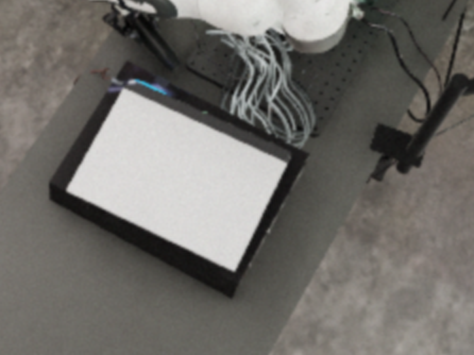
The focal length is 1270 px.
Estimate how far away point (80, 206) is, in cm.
240.7
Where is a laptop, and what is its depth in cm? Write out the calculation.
Pixel: (220, 170)
Endpoints: (98, 133), (264, 212)
Size in the image = sqrt((264 - 98)^2 + (212 - 133)^2) = 184 px
Real size: about 34.0 cm
Depth = focal length * real size / size in the image = 1270 * 34.0 / 184 = 234.7 cm
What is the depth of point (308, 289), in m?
3.30
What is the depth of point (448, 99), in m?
2.26
